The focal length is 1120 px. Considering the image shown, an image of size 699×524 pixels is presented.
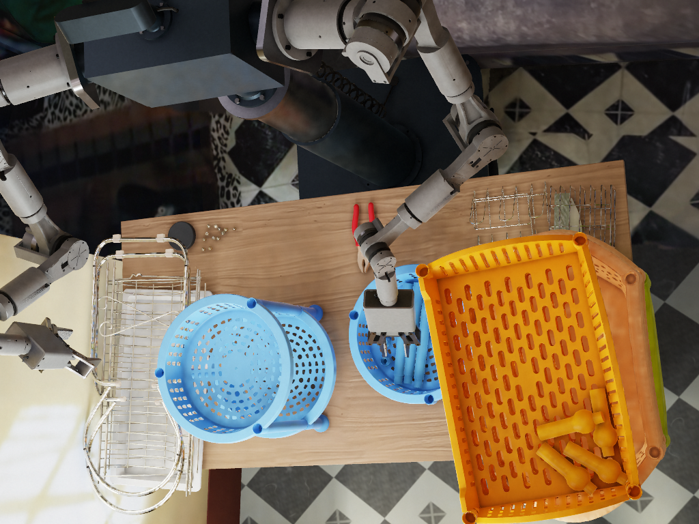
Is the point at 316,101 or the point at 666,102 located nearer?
the point at 316,101

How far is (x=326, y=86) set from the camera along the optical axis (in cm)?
244.7

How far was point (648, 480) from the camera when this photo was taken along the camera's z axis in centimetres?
289.5

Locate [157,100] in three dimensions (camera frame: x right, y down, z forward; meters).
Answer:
(-0.348, -0.293, 2.027)

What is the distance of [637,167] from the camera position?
2.986 meters

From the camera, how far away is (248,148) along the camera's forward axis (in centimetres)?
340.1

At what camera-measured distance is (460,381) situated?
1.949 metres

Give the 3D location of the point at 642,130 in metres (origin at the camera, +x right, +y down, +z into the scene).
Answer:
(0.783, -0.352, 2.993)

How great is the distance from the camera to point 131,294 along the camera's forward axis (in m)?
2.634

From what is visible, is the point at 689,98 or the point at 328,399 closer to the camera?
the point at 328,399

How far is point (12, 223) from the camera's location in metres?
3.678

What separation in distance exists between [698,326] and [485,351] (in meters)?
1.156

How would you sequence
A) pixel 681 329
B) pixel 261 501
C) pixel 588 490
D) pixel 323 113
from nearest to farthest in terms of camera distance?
pixel 588 490, pixel 323 113, pixel 681 329, pixel 261 501

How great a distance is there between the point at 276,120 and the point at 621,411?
3.020 ft

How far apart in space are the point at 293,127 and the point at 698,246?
1.206 meters

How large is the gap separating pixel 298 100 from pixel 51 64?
51.2cm

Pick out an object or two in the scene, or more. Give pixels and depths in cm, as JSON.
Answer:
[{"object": "metal wire dish rack", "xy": [106, 441], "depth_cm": 252.2}, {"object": "orange crate", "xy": [528, 379], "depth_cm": 192.3}, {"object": "orange tube", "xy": [610, 437], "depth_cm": 184.7}]

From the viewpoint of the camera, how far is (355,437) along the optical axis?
242.8 cm
